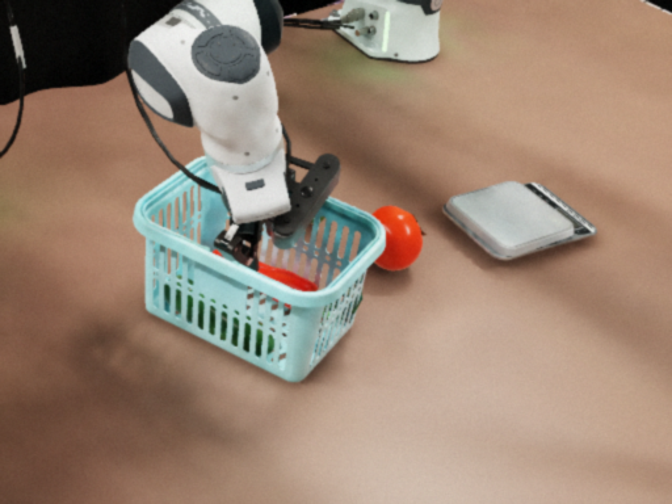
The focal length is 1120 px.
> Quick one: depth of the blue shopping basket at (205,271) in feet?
It's 4.3 feet away.
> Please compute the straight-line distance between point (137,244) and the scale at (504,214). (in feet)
1.7 feet or so.
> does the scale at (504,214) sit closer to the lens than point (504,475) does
nope
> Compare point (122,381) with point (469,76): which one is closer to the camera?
That would be point (122,381).
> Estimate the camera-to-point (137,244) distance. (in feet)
Looks like 5.0 feet.
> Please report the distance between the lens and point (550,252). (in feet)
5.4 feet or so.
